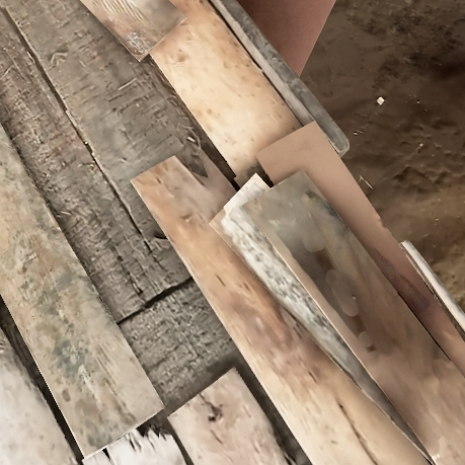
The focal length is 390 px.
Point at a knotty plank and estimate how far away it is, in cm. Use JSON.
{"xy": [248, 436], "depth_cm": 32.8}
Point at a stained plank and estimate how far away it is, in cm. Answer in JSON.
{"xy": [85, 396], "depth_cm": 32.9}
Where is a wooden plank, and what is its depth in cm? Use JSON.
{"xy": [119, 11], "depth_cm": 41.7}
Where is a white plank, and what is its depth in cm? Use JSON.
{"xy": [25, 429], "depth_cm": 33.4}
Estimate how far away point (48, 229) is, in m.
0.37
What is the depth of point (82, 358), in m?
0.34
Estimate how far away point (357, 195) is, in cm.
35.4
